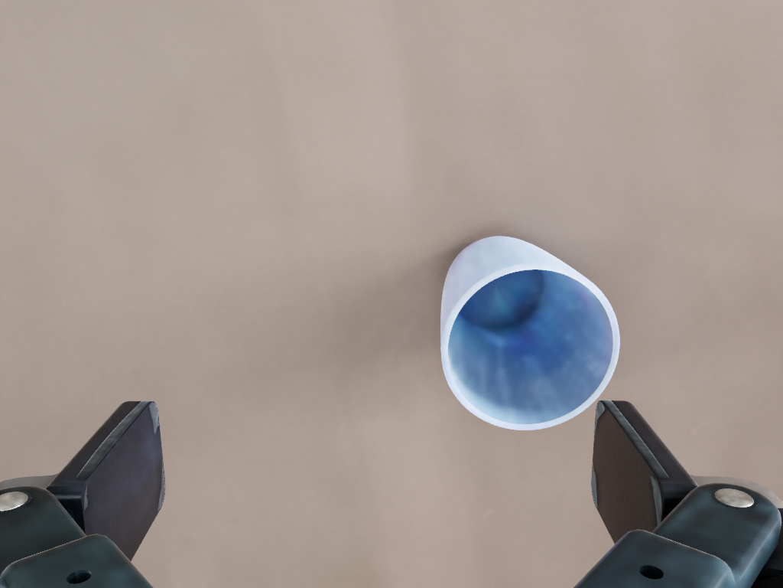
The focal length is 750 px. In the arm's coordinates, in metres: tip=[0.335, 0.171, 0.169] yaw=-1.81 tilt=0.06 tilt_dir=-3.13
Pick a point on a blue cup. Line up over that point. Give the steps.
Blue cup: at (534, 346)
Where the gripper would land: (378, 200)
Error right in the image ≈ 0.084 m
Error up in the image ≈ -0.072 m
Image right, in the arm's axes = (cos(yaw), sin(yaw)) = (cos(-1.81), sin(-1.81)) = (-0.237, -0.972)
Image up, in the arm's axes = (-sin(yaw), cos(yaw)) = (0.972, -0.237)
Move = error right × image right + error up × image up = 0.084 × (-0.237, -0.972) + (-0.072) × (0.972, -0.237) = (-0.090, -0.065) m
Goal = tip + move = (0.335, 0.171) + (-0.090, -0.065) = (0.245, 0.106) m
Length of the move = √((-0.090)² + (-0.065)²) = 0.111 m
Lined up to begin with (within 0.02 m)? 0.111 ≥ 0.02, so no
